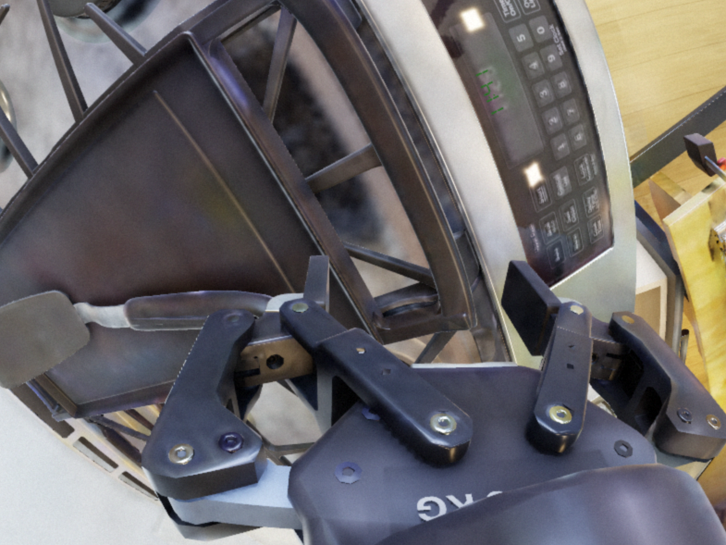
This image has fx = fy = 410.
what depth is the spatula at (29, 338) at
[cm] Round it.
27 cm.

Please tell me the depth of the griddle at (106, 215) as seen from the camera. [cm] Round it.
23 cm.

I want to know how far the point at (66, 151) is from the camera. [cm] Round it.
20 cm.

Which sits further from the lens, the point at (562, 367) or the point at (178, 482)?
The point at (562, 367).

camera to the point at (26, 40) longer than camera to the point at (24, 176)? Return a boolean.
False

How far off is the point at (395, 208) from the point at (66, 151)? [cm] Round it.
23 cm.

what is distance of the point at (100, 66) to the camera
[cm] Round it.
26 cm.

